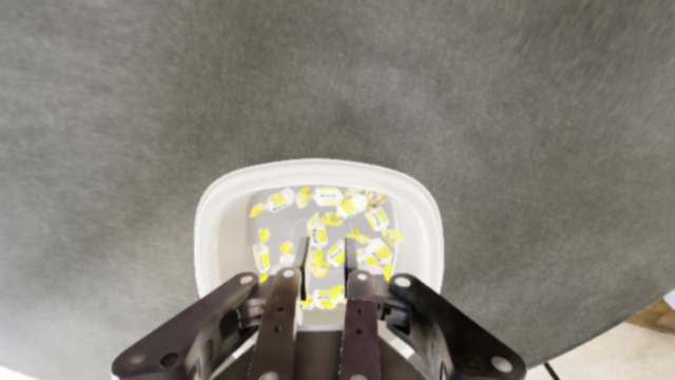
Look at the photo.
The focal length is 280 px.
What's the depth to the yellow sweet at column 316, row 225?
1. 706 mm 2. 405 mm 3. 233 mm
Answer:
3
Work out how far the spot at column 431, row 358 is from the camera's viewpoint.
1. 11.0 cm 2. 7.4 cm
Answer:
1
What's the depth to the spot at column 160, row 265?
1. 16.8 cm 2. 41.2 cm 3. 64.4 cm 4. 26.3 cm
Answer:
4
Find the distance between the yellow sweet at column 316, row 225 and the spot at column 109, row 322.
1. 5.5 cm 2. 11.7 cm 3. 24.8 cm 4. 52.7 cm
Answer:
3
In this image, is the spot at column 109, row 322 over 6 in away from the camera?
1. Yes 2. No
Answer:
1
